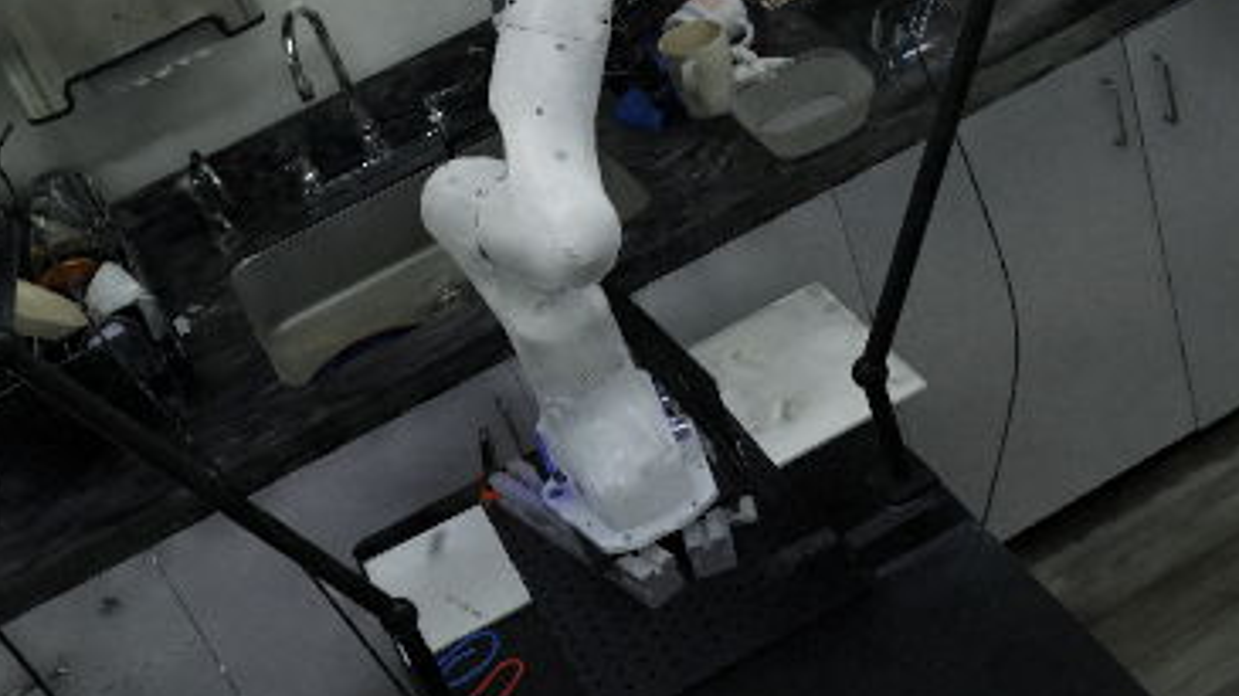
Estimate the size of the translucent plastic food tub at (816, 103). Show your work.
Actual size ≈ 17.8 cm
Edge pixels: (746, 131), (868, 70)
Size in the image = √((868 - 746)² + (131 - 70)²) = 136 px
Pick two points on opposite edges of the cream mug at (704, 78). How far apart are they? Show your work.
Actual size ≈ 13.4 cm
Edge pixels: (686, 24), (716, 115)
Size in the image = √((716 - 686)² + (115 - 24)²) = 96 px
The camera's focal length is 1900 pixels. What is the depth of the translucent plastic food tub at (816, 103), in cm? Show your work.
Depth = focal length · actual size / size in the image = 1900 · 17.8 / 136 = 248.7 cm
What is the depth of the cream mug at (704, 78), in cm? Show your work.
Depth = focal length · actual size / size in the image = 1900 · 13.4 / 96 = 265.2 cm
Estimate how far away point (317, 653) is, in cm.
242.5
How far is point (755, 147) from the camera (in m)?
2.489
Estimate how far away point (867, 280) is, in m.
2.540
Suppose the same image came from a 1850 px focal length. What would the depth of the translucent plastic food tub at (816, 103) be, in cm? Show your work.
Depth = focal length · actual size / size in the image = 1850 · 17.8 / 136 = 242.1 cm
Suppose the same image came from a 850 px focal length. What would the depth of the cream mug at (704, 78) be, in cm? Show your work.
Depth = focal length · actual size / size in the image = 850 · 13.4 / 96 = 118.6 cm
